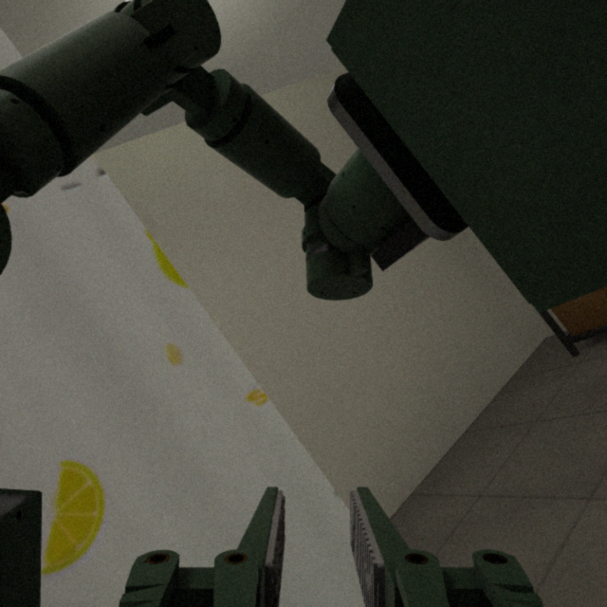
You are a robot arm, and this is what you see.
- camera range gap the surface at (x=249, y=127) over the surface at (x=152, y=63) (cm): 16.4
- depth reading for the surface at (x=370, y=115) (cm): 41.7
- the surface at (x=414, y=585) depth (from camera) (cm): 10.6
- the surface at (x=561, y=229) depth from viewpoint (cm): 32.4
